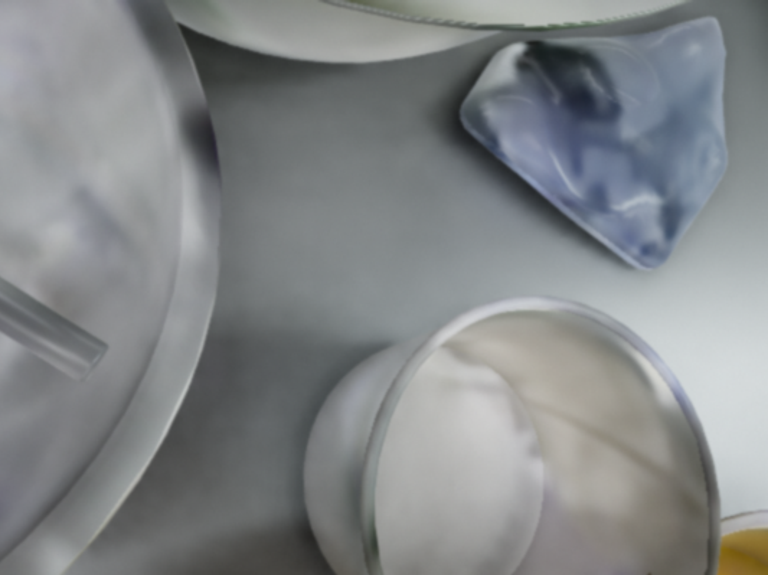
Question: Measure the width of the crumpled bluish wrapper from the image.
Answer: 4.7 inches

